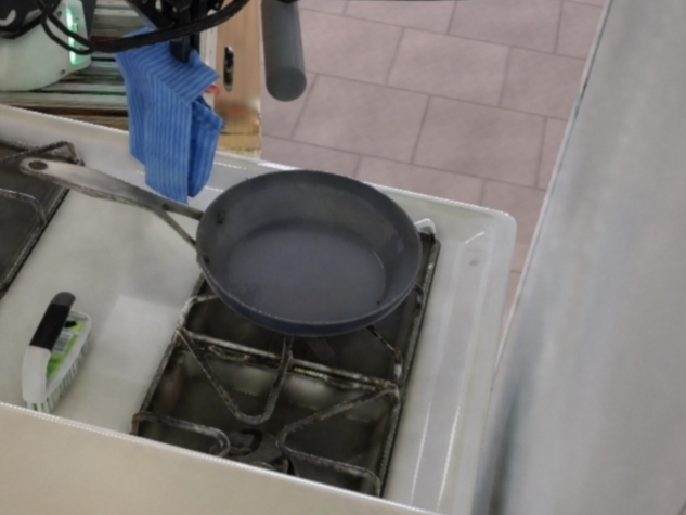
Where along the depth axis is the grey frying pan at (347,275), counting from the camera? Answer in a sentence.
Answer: From the lens, the grey frying pan at (347,275) is about 101.6cm away.
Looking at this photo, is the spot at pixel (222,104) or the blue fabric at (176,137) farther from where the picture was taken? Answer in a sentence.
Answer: Of the spot at pixel (222,104) and the blue fabric at (176,137), the more remote from the camera is the spot at pixel (222,104).
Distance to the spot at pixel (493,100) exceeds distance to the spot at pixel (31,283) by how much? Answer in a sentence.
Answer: The spot at pixel (493,100) sits deeper in the scene than the spot at pixel (31,283), by 184.5cm.
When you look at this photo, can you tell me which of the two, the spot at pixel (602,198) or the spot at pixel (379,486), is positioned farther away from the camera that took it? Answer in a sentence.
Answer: Looking at the spot at pixel (602,198) and the spot at pixel (379,486), the one further back is the spot at pixel (379,486).
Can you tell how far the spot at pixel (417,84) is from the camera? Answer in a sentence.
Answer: Seen from the camera, the spot at pixel (417,84) lies at a depth of 289.6cm.
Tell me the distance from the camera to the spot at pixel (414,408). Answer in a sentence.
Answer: In this image, the depth of the spot at pixel (414,408) is roughly 96.9cm.
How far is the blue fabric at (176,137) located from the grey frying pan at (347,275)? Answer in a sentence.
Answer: Taking depth into account, the blue fabric at (176,137) and the grey frying pan at (347,275) are 21.1cm apart.
